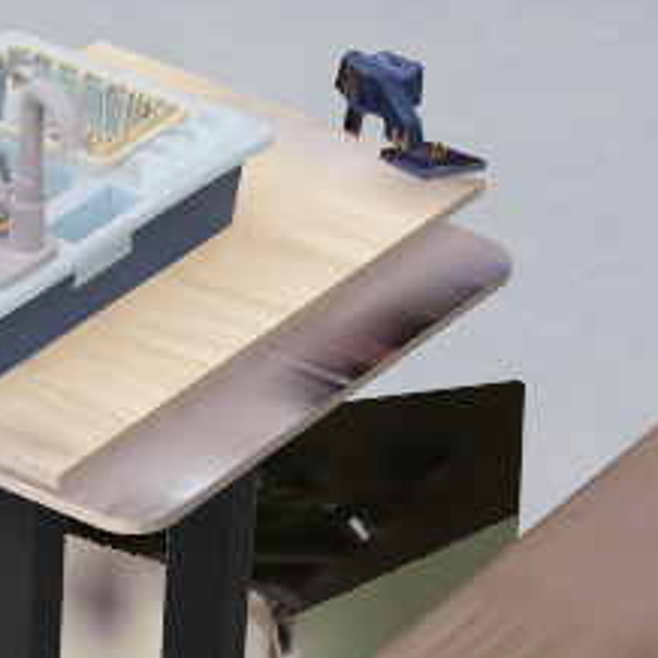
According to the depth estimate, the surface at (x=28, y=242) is 3.82 m from the camera.
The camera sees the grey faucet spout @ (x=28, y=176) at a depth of 3.79 m.
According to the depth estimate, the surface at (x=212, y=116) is 4.01 m from the camera.
